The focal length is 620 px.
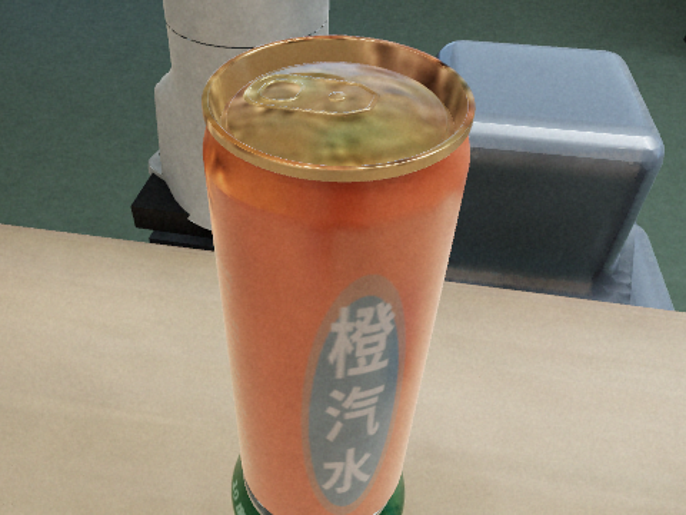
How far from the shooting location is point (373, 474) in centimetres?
18.2

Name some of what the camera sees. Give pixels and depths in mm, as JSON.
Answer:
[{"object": "orange can", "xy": [330, 158], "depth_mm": 114}]

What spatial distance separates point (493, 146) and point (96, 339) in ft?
1.230

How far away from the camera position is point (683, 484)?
35.2 centimetres

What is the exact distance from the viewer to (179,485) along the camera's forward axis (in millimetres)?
334

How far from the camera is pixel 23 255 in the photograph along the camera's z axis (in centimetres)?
45.8

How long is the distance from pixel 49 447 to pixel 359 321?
0.290 m

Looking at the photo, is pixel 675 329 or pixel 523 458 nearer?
pixel 523 458

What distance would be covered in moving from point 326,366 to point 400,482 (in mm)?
111

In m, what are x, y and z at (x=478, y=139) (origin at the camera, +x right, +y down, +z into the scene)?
(0.121, -0.106, 0.570)

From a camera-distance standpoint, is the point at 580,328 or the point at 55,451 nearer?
the point at 55,451

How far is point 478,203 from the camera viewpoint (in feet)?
2.006

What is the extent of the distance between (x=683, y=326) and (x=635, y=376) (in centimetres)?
6.4

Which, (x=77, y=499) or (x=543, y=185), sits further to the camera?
(x=543, y=185)

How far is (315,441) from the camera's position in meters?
0.162

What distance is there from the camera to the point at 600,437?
0.371 metres

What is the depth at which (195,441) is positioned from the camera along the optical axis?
35.4 cm

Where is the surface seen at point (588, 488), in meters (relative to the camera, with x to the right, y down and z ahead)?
(0.133, 0.125, 0.347)
